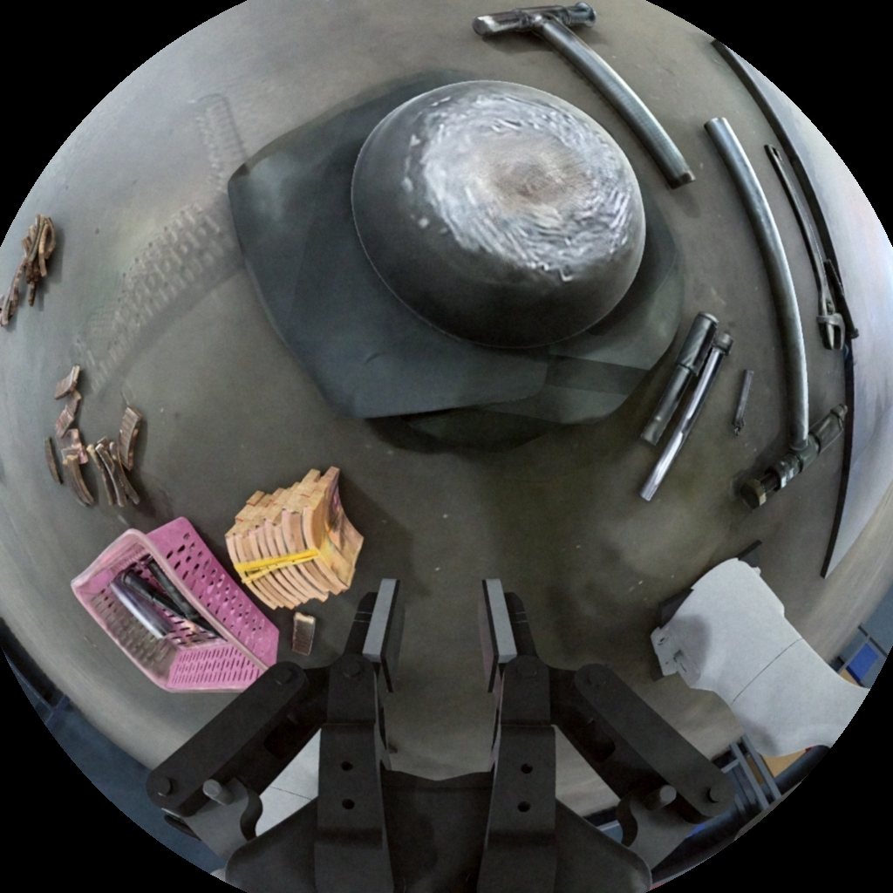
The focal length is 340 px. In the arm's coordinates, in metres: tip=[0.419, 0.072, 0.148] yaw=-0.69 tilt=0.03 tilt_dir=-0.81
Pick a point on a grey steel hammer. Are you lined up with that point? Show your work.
Grey steel hammer: pixel (672, 158)
Going straight down, the gripper lands at: (437, 468)
Offset right in the image ≈ 0.178 m
Offset up in the image ≈ 0.253 m
Image right, in the arm's axes = (cos(yaw), sin(yaw)) = (cos(-0.69), sin(-0.69)) = (0.771, -0.637)
Image up, in the arm's axes = (-sin(yaw), cos(yaw)) = (0.637, 0.771)
Move = offset right × image right + offset up × image up = 0.178 × (0.771, -0.637) + 0.253 × (0.637, 0.771) = (0.298, 0.082) m
Target = tip + move = (0.419, 0.072) + (0.298, 0.082) = (0.717, 0.154) m
Distance to move = √(0.298² + 0.082²) = 0.309 m
Lined up (within 0.02 m)? 0.309 ≥ 0.02, so no
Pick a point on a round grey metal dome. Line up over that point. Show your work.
Round grey metal dome: pixel (501, 184)
Going straight down, the gripper lands at: (437, 468)
Offset right in the image ≈ 0.032 m
Offset up in the image ≈ 0.176 m
Image right, in the arm's axes = (cos(yaw), sin(yaw)) = (cos(-0.69), sin(-0.69)) = (0.771, -0.637)
Image up, in the arm's axes = (-sin(yaw), cos(yaw)) = (0.637, 0.771)
Move = offset right × image right + offset up × image up = 0.032 × (0.771, -0.637) + 0.176 × (0.637, 0.771) = (0.137, 0.115) m
Target = tip + move = (0.419, 0.072) + (0.137, 0.115) = (0.556, 0.187) m
Distance to move = √(0.137² + 0.115²) = 0.179 m
Already lined up (within 0.02 m)? 0.179 ≥ 0.02, so no
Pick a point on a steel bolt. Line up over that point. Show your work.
Steel bolt: pixel (719, 342)
Going straight down, the gripper lands at: (437, 468)
Offset right in the image ≈ 0.229 m
Offset up in the image ≈ 0.109 m
Image right, in the arm's axes = (cos(yaw), sin(yaw)) = (cos(-0.69), sin(-0.69)) = (0.771, -0.637)
Image up, in the arm's axes = (-sin(yaw), cos(yaw)) = (0.637, 0.771)
Move = offset right × image right + offset up × image up = 0.229 × (0.771, -0.637) + 0.109 × (0.637, 0.771) = (0.246, -0.062) m
Target = tip + move = (0.419, 0.072) + (0.246, -0.062) = (0.665, 0.010) m
Distance to move = √(0.246² + (-0.062)²) = 0.254 m
Already lined up (within 0.02 m)? 0.254 ≥ 0.02, so no
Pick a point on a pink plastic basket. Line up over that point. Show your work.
Pink plastic basket: pixel (105, 565)
Going straight down, the gripper lands at: (437, 468)
Offset right in the image ≈ -0.333 m
Offset up in the image ≈ -0.082 m
Image right, in the arm's axes = (cos(yaw), sin(yaw)) = (cos(-0.69), sin(-0.69)) = (0.771, -0.637)
Image up, in the arm's axes = (-sin(yaw), cos(yaw)) = (0.637, 0.771)
Move = offset right × image right + offset up × image up = -0.333 × (0.771, -0.637) + (-0.082) × (0.637, 0.771) = (-0.309, 0.149) m
Target = tip + move = (0.419, 0.072) + (-0.309, 0.149) = (0.110, 0.221) m
Distance to move = √((-0.309)² + 0.149²) = 0.343 m
Already lined up (within 0.02 m)? 0.343 ≥ 0.02, so no
